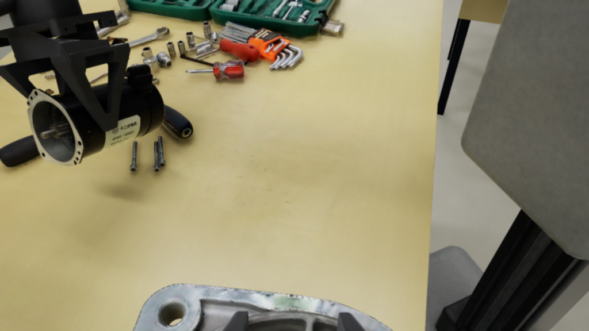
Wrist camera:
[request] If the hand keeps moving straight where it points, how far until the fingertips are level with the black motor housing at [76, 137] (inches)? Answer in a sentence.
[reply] For the fingertips to be even with the black motor housing at [76, 137], the arm must advance 10.7 inches.
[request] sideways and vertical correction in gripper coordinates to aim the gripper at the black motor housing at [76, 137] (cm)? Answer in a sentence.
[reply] In the gripper frame, pointing the fingers straight at the black motor housing at [76, 137] calls for a shift of 18.5 centimeters to the left and 4.4 centimeters down.
